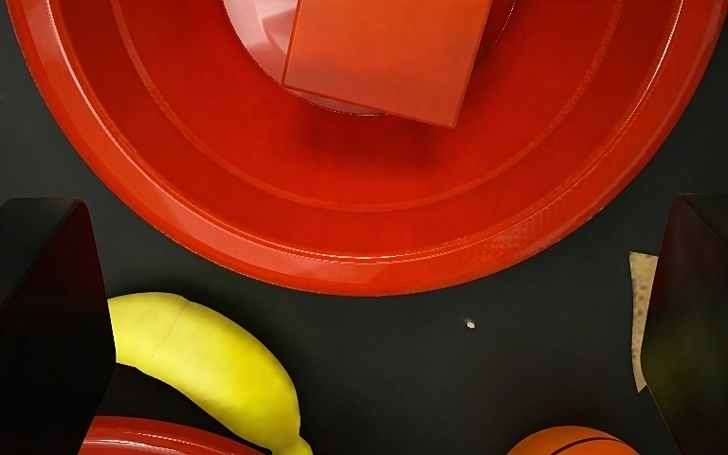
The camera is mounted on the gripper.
ok so the yellow banana at <221, 367> and point <693, 194>, which one is further away from the camera in this shot
The yellow banana at <221, 367> is further.
What distance separates point <313, 198> from the camera?
It's roughly 21.0 cm from the lens.
I want to know how far point <101, 431> is from the camera.
About 22.1 cm from the camera.
Distance of point <176, 247> from the lens?
About 25.4 cm from the camera.
How far is point <304, 87> from where the picture was taken?
Looks like 18.5 cm.
Estimate the camera's range to point <612, 165>.
Estimated at 18.5 cm.
